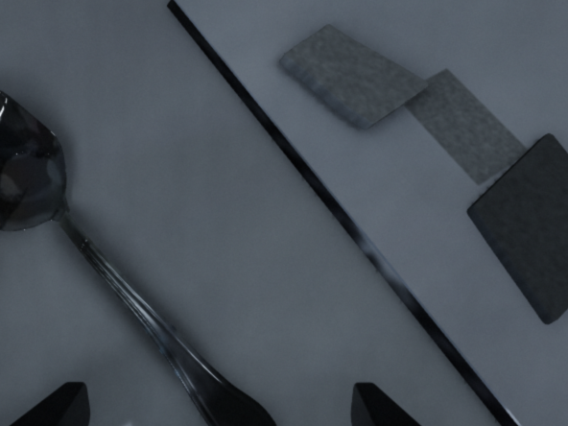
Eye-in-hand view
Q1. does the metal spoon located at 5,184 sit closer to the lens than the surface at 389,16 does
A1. Yes

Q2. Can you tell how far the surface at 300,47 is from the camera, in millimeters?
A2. 242 mm

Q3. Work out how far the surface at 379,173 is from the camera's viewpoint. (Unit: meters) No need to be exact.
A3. 0.22 m

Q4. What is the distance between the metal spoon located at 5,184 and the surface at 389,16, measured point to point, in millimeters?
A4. 218 mm

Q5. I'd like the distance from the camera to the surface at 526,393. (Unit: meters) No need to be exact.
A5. 0.19 m

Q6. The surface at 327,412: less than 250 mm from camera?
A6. Yes

